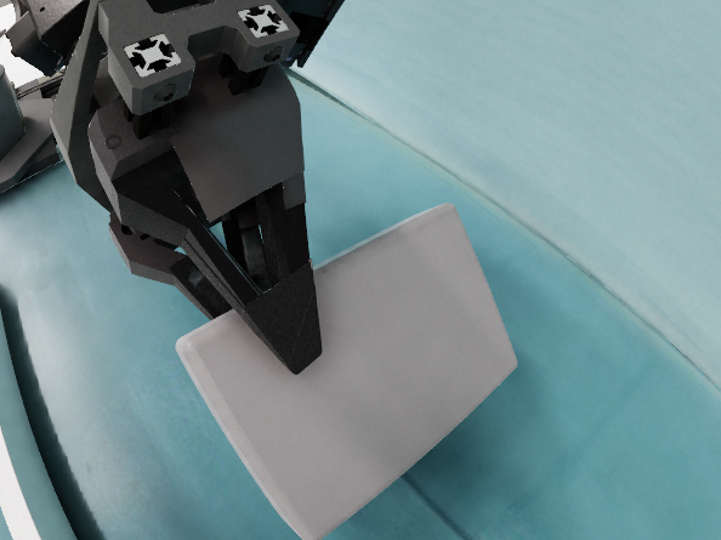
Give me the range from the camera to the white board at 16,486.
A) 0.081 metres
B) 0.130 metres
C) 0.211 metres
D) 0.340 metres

B

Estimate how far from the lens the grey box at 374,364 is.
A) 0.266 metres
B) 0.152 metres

B

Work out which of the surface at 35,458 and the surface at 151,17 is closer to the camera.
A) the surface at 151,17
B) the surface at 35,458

A

